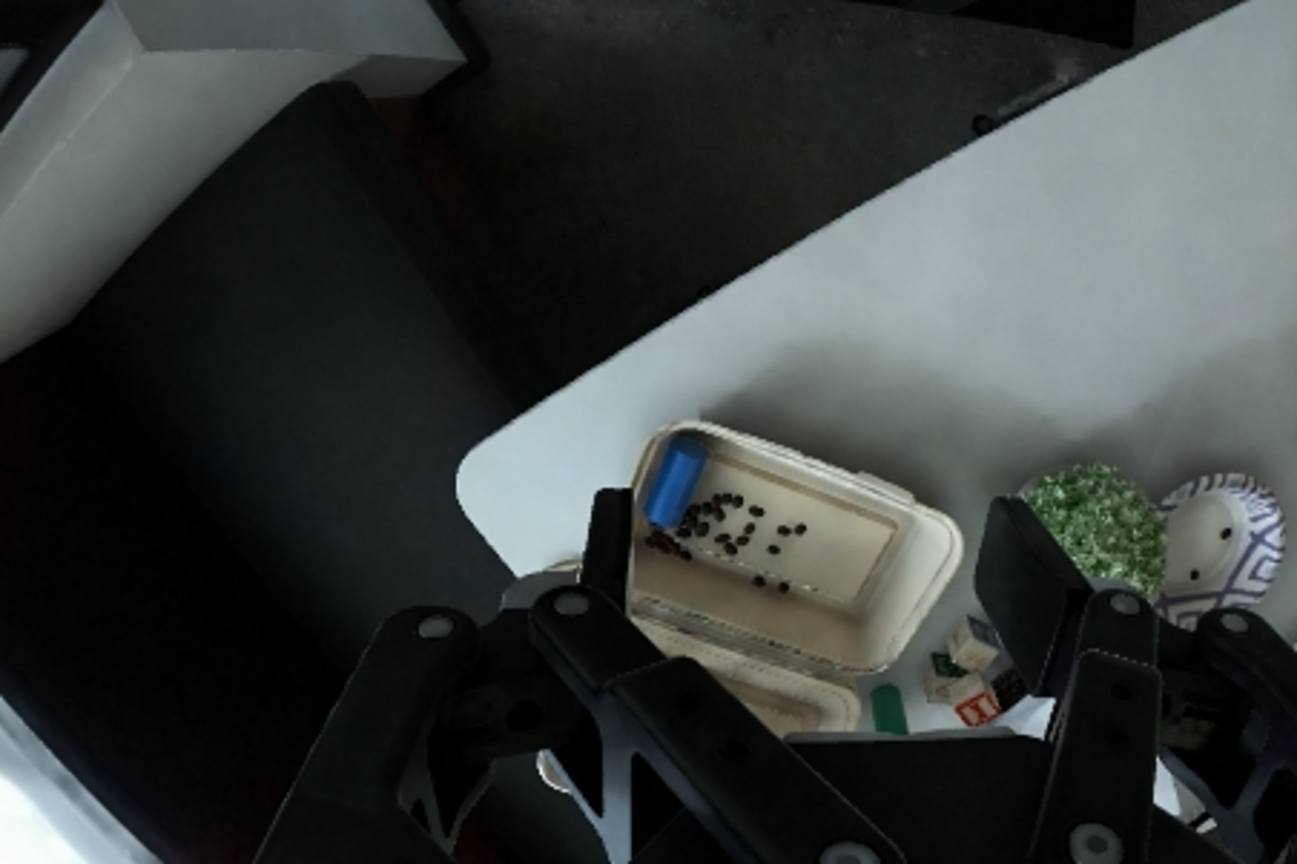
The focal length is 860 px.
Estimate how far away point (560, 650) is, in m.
0.108
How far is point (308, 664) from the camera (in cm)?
106.6
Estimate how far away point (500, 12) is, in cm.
111.4
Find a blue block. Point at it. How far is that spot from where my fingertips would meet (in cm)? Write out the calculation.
Where the fingertips would meet: at (808, 520), depth ~ 17.0 cm
Blue block: at (670, 515), depth ~ 61.4 cm
Ahead = object depth - fingertip depth = 61.4 - 17.0 = 44.4 cm
Right of the fingertips ~ -1.9 cm
Down from the fingertips ~ 0.0 cm
Total distance = sqrt(ahead**2 + right**2 + down**2) = sqrt(44.4**2 + (-1.9)**2 + 0.0**2) = 44.4 cm
